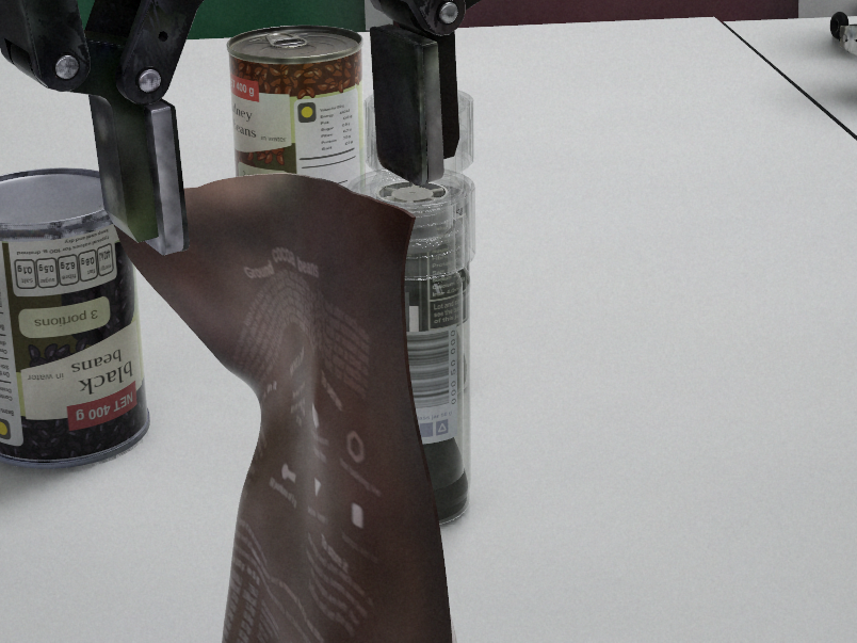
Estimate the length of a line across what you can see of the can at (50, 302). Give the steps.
True size ~ 12.8 cm
Edge pixels: (36, 169), (68, 467)
Apparent size = sqrt((68 - 36)**2 + (467 - 169)**2) = 300 px
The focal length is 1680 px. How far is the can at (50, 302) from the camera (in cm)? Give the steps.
Distance from the camera = focal length * true size / apparent size = 1680 * 12.8 / 300 = 71.7 cm
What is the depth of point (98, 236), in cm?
67.2
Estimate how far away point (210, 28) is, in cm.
197.0
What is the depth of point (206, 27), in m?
1.97
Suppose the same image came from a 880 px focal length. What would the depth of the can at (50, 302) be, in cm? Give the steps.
Distance from the camera = focal length * true size / apparent size = 880 * 12.8 / 300 = 37.5 cm
